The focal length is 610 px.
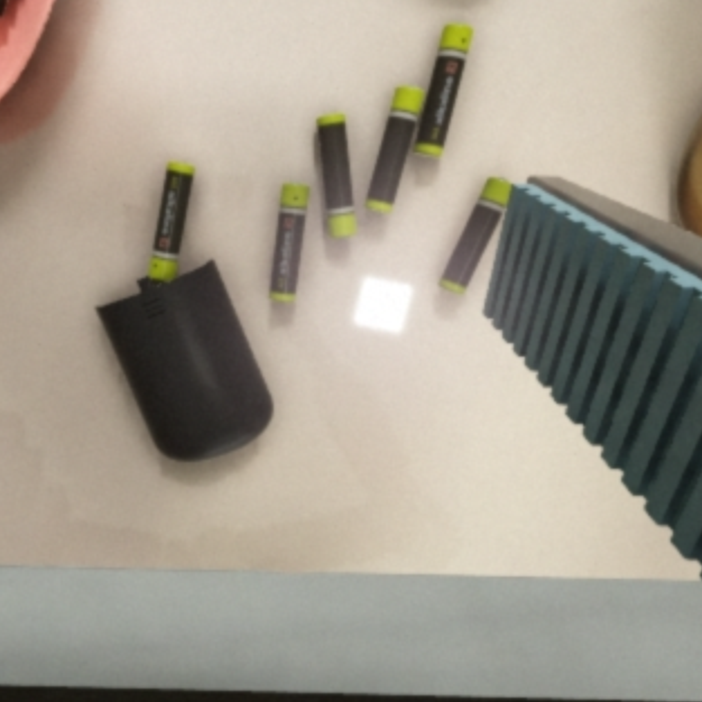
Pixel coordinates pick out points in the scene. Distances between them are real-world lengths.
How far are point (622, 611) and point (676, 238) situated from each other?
2.32 inches

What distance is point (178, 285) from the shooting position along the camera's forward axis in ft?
0.695

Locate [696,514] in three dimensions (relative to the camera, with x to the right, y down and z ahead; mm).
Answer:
(29, 15, 63)

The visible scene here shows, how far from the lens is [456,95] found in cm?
22.6

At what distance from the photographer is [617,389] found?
75mm

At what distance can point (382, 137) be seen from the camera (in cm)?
22.8

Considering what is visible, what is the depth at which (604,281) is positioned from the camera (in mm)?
78

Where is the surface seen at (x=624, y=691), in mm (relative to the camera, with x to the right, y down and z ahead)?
(9, 12, 24)

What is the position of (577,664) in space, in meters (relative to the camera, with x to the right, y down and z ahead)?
(0.008, 0.011, 0.024)

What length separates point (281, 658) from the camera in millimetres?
23

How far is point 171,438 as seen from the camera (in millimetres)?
227

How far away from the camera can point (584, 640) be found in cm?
2.5

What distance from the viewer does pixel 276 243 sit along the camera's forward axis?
226 mm
